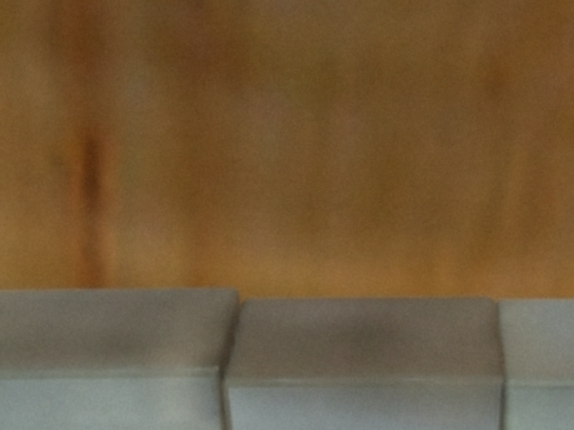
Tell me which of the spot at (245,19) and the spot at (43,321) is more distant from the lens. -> the spot at (245,19)
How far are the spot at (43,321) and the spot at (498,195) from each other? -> approx. 8.8 centimetres
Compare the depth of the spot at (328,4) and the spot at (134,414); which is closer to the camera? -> the spot at (134,414)
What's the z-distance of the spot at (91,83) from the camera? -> approx. 16.9 centimetres
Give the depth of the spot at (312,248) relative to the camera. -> approx. 17.7 centimetres
